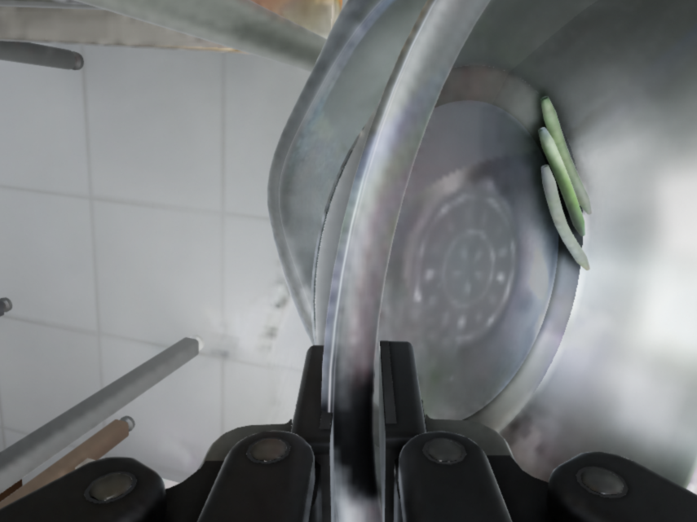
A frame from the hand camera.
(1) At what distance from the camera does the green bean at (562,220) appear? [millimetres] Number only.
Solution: 234
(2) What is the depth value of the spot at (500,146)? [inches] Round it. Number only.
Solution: 8
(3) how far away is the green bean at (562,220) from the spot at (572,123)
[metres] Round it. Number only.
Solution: 0.04
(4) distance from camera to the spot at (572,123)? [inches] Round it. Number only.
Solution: 9
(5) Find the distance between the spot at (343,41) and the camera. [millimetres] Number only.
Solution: 330
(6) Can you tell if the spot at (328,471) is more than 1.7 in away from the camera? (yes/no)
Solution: yes
